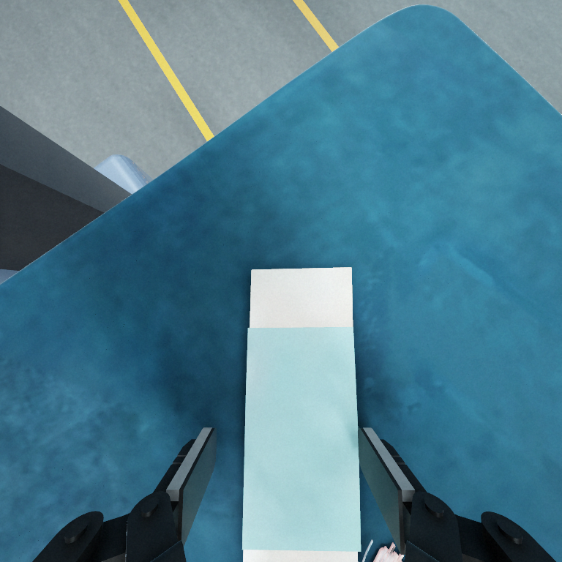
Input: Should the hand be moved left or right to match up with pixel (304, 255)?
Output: right
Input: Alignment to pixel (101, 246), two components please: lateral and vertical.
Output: 0.130m left, 0.120m up
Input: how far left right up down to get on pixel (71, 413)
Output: 0.141m left, 0.009m up
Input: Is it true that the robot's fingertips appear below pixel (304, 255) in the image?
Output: yes
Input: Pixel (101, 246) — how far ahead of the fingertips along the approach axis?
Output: 0.010m
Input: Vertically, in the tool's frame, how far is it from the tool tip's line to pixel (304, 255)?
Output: 0.113m up
